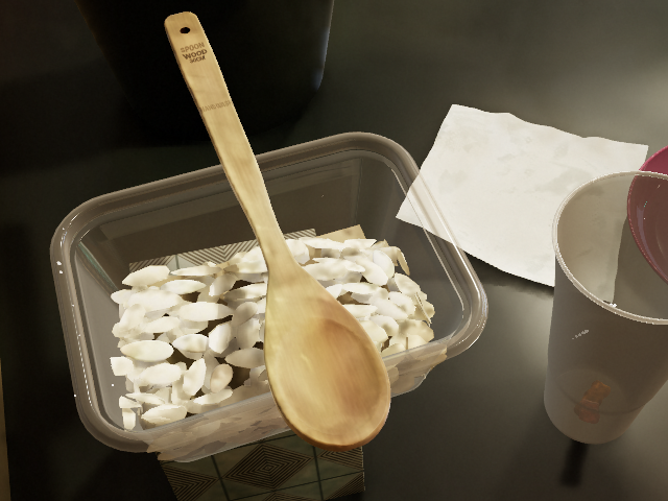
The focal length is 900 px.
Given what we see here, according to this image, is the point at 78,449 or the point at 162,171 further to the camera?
the point at 162,171

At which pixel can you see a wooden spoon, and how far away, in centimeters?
[337, 377], 37.7 centimeters

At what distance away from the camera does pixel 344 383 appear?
1.227ft

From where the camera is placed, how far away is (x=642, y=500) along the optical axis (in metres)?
0.551

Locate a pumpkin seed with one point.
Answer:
[197,340]

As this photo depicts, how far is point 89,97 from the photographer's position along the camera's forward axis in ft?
2.610

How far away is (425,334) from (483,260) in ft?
0.762

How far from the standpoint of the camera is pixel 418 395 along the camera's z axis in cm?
60.2

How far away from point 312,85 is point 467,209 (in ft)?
0.578

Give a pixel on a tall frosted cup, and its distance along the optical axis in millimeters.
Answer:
(638,266), 530 millimeters

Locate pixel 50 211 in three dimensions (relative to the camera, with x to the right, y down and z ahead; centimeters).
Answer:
(-22.4, -3.1, 71.5)

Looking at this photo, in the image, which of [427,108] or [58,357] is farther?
[427,108]

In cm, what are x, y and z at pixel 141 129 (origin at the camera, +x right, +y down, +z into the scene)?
(-16.4, -10.2, 76.8)

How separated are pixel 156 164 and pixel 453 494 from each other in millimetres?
363

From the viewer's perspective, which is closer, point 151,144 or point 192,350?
point 192,350

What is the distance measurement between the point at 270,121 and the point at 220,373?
372 mm

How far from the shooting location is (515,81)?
78.9 centimetres

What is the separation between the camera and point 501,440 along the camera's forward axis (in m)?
0.579

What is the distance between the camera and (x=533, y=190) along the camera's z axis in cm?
70.8

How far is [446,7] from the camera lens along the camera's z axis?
85.6 centimetres
